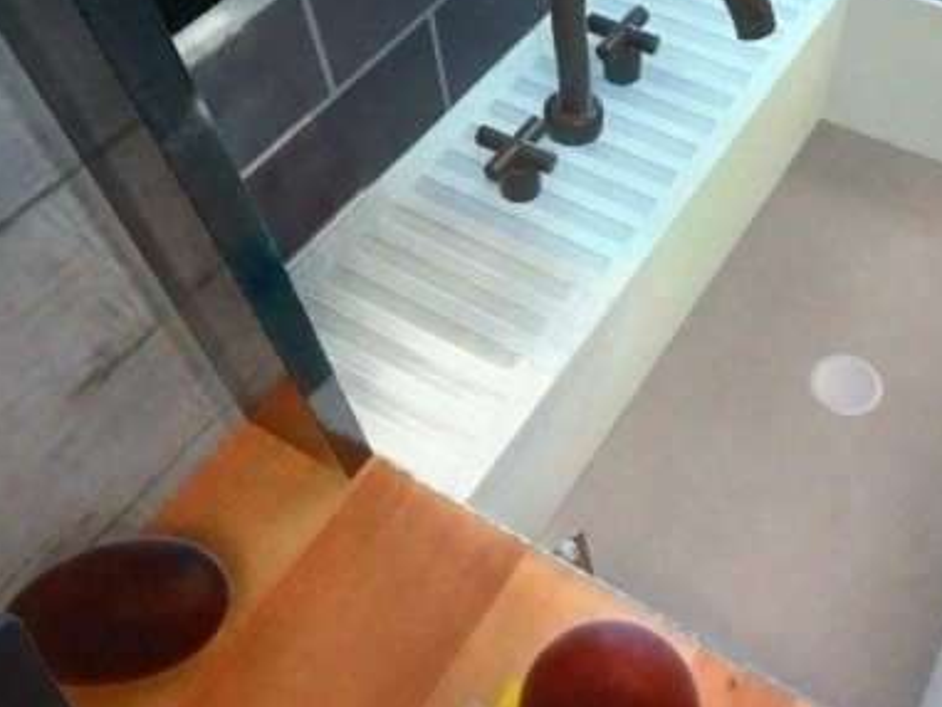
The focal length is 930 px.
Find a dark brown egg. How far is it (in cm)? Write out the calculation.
Position in the image: (75, 606)
Edge pixels: (92, 546), (157, 677)
Size in pixels = √((157 − 92)² + (677 − 546)²) = 146 px
Real size ≈ 3.9 cm
Depth = focal length × real size / size in pixels = 930 × 3.9 / 146 = 24.8 cm
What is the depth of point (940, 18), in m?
0.46
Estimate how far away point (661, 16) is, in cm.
44.9
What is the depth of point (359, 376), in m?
0.33
